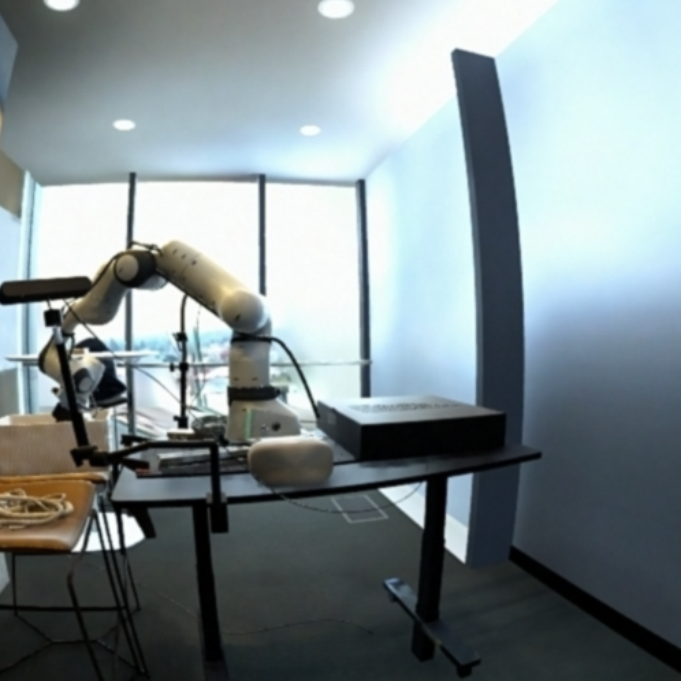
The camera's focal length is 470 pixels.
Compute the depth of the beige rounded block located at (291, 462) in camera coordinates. roughly 0.965 meters
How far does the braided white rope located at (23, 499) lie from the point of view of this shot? roughly 0.931 meters
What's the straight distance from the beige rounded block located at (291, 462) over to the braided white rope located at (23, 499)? roughly 0.686 meters
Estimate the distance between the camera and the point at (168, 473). roughly 1.001 meters
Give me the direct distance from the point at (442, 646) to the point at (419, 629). roughly 0.176 meters
